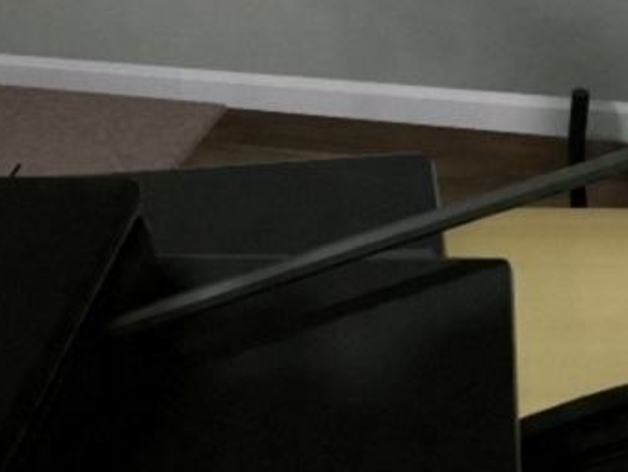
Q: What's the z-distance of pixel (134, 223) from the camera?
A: 0.195 metres from the camera.
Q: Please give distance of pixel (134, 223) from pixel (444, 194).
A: Around 1.474 metres.
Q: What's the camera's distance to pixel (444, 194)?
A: Depth: 1.643 metres.
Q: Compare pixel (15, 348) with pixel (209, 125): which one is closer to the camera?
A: Pixel (15, 348).
